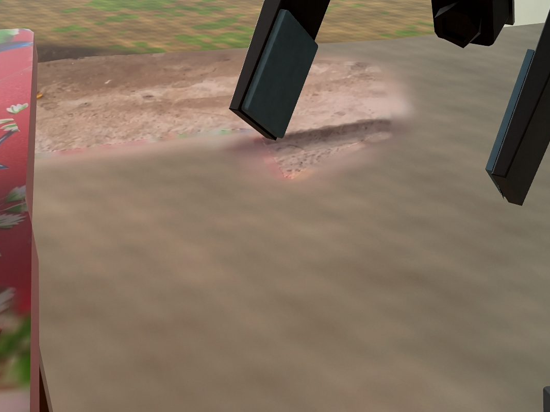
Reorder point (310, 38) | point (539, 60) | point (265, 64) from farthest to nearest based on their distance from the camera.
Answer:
point (310, 38) > point (265, 64) > point (539, 60)

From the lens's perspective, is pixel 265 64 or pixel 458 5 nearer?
pixel 265 64

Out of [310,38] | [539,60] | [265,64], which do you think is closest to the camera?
[539,60]

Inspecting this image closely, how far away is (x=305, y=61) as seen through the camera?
0.947 feet

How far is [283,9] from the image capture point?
0.271 metres

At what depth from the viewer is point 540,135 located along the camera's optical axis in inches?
9.32

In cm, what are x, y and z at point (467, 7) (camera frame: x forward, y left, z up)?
(28.7, -7.0, 7.2)

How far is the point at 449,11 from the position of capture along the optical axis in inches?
11.35

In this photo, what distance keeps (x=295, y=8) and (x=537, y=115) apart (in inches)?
3.82

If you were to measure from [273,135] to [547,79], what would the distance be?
10.3 cm

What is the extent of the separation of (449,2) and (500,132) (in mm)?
86

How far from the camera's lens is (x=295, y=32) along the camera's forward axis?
0.911 feet

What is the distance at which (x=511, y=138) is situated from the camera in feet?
0.732

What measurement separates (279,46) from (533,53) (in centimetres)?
8.6

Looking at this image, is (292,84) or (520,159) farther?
(292,84)

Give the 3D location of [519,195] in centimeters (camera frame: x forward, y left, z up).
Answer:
(24.0, -7.5, 0.3)

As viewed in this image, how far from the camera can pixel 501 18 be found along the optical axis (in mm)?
297

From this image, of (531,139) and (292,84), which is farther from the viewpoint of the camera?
(292,84)

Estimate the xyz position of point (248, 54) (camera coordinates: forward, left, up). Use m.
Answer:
(0.270, 0.009, 0.052)

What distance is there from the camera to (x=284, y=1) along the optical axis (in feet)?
0.893

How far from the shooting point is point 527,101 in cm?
22.4

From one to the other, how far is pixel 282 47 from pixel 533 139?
92 mm
